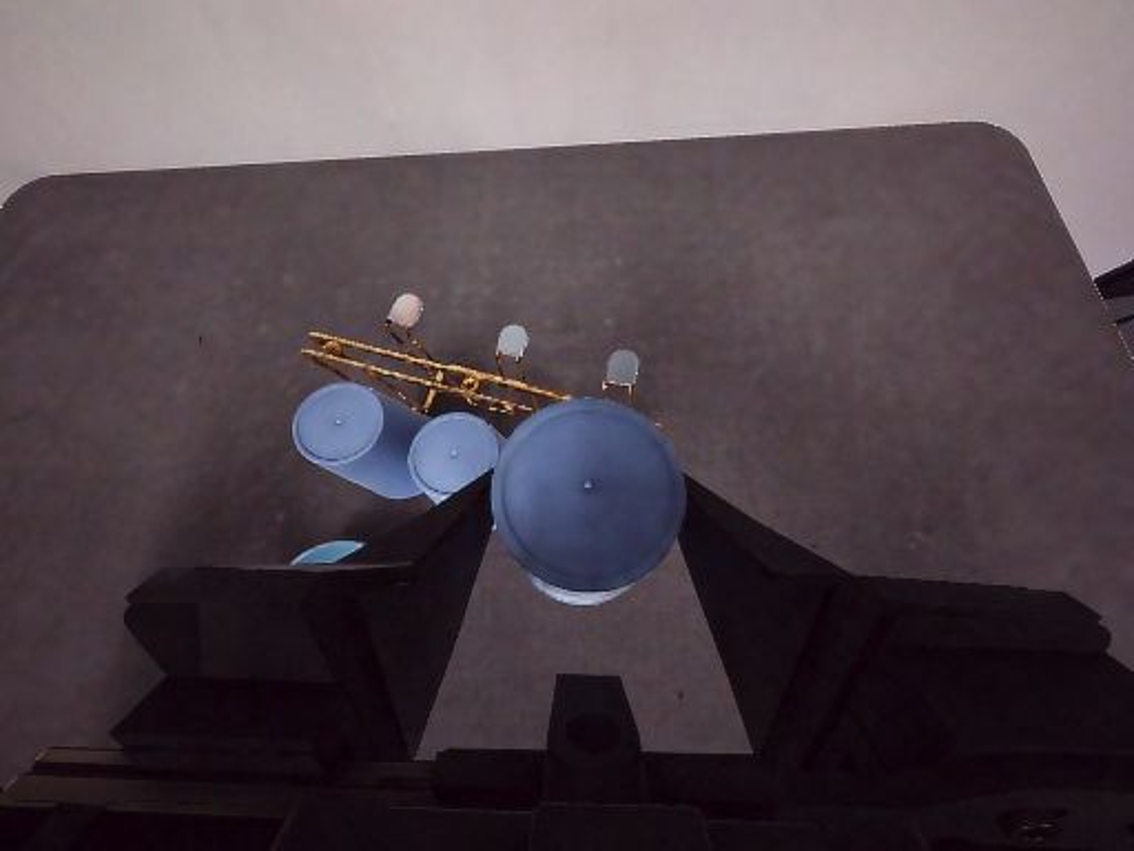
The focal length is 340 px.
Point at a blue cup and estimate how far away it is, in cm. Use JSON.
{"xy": [552, 477], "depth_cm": 9.9}
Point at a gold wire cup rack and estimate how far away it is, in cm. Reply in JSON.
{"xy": [514, 337], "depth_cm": 23.4}
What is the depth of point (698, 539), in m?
0.096
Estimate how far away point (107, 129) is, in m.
0.443
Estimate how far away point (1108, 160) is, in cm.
52.6
